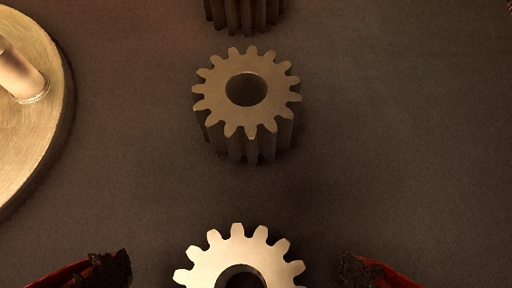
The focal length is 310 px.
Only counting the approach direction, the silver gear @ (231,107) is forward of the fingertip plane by 0.027 m.
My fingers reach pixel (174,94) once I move 0.033 m left, 0.061 m up and 0.061 m forward.
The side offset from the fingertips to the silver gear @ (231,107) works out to 0.003 m left.
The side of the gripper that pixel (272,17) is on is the right.
